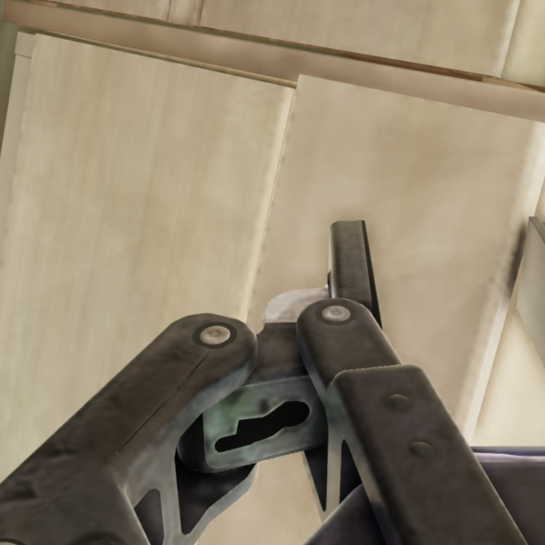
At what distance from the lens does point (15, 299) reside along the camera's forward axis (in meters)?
0.677

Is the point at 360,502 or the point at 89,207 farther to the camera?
the point at 89,207

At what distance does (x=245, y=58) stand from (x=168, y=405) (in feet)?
1.442

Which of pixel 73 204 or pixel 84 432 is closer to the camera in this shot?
pixel 84 432

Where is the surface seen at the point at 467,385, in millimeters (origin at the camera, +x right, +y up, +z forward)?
(41, -24, 172)

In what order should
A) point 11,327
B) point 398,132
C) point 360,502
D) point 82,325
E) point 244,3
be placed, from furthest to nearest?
point 11,327, point 82,325, point 244,3, point 398,132, point 360,502

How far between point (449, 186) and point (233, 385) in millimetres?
79

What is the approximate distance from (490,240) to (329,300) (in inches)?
2.15

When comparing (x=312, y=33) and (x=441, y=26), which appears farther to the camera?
(x=312, y=33)

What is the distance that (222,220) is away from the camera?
52.6 centimetres

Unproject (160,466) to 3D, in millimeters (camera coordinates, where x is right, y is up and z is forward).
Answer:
(-14, -24, 104)

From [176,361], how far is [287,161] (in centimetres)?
9.7

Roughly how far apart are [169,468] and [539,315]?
84mm

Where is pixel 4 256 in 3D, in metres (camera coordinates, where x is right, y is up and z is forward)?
(-0.219, 0.013, 0.686)

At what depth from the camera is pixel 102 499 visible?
3.54 inches

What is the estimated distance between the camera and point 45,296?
2.134ft

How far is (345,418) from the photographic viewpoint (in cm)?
9.7

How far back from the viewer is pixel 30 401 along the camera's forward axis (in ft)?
2.186

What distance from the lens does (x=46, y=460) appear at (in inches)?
3.75

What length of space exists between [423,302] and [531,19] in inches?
11.27

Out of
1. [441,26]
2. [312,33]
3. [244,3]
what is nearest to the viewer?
[441,26]

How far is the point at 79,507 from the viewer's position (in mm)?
89

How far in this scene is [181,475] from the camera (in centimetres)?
12.7
